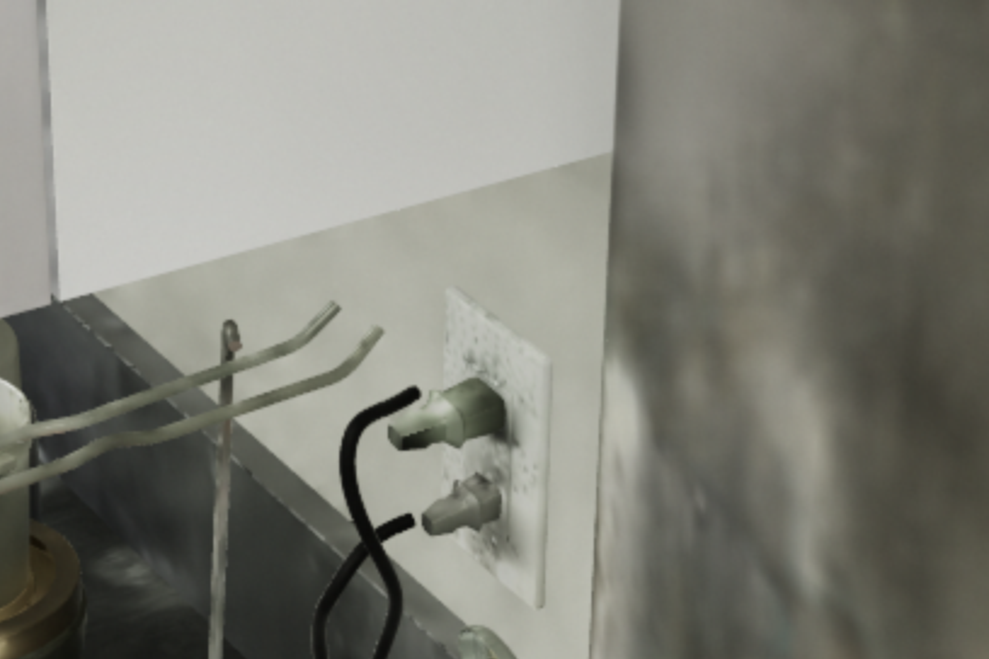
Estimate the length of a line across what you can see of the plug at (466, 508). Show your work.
Actual size ≈ 3.0 cm
Endpoints: (440, 535), (491, 483)
Size in pixels = √((491 - 440)² + (535 - 483)²) = 73 px
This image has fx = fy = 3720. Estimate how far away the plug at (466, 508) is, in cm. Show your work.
Distance from the camera = focal length × actual size / size in pixels = 3720 × 3.0 / 73 = 152.9 cm
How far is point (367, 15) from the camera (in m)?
1.07
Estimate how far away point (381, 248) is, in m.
1.53
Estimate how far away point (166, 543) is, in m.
1.75
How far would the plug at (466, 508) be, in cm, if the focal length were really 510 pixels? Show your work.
Distance from the camera = focal length × actual size / size in pixels = 510 × 3.0 / 73 = 21.0 cm
